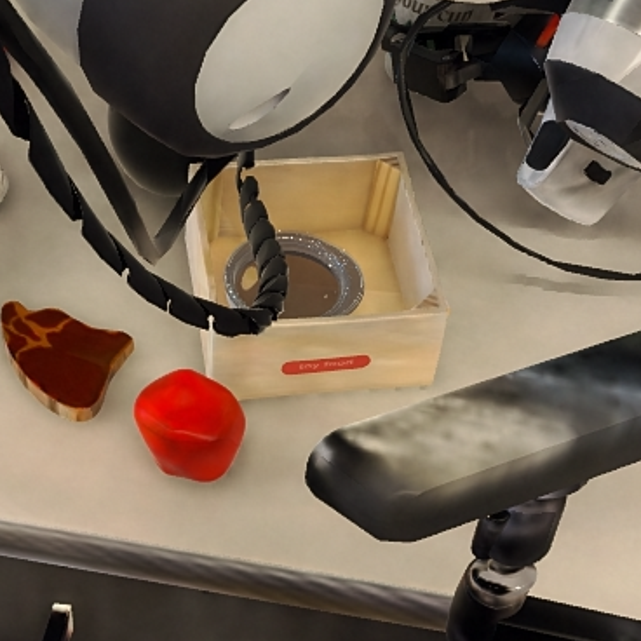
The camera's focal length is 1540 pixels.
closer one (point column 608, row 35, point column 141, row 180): point column 608, row 35
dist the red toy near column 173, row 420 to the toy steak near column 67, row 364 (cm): 9.6
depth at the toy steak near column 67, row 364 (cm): 88.5
